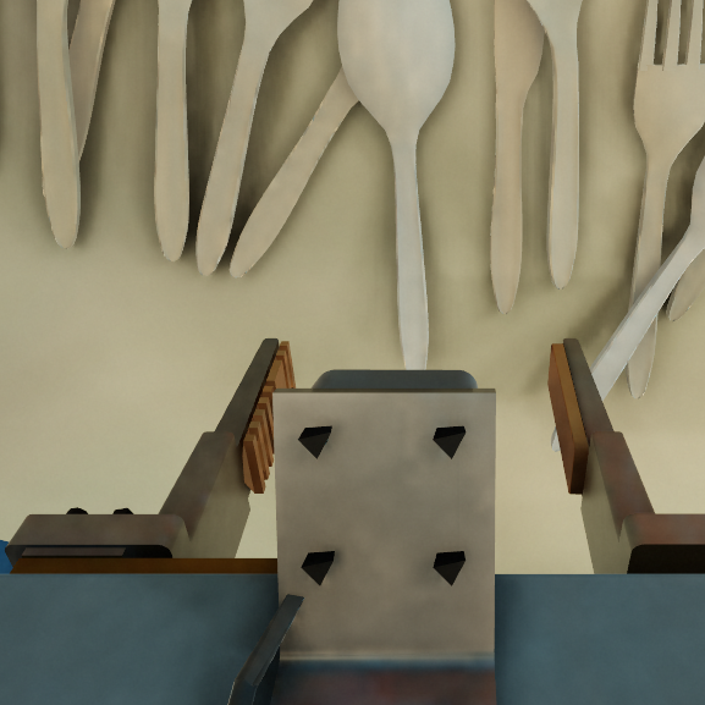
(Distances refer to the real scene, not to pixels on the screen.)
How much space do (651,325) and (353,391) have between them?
179 mm

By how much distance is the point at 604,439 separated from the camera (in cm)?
13.2

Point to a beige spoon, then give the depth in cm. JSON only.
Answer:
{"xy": [384, 37], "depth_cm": 17.8}

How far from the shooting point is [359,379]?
94mm

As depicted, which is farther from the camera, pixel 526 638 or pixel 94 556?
pixel 94 556

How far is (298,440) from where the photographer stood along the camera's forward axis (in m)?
0.082

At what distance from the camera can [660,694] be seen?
83 millimetres

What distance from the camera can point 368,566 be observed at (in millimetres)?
87

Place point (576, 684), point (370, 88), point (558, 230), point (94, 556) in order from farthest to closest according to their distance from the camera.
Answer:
point (558, 230) → point (370, 88) → point (94, 556) → point (576, 684)

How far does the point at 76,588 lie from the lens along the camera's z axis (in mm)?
106

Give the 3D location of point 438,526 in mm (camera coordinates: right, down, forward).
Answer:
(11, 21, 84)

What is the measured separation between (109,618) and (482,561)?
5.2 cm

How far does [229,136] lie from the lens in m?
0.205

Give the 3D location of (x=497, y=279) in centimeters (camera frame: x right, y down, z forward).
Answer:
(5.2, -2.6, 23.0)

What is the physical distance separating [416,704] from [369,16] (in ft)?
0.538

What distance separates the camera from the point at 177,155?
21.4cm

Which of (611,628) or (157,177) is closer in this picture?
(611,628)

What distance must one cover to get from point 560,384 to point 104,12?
0.168m
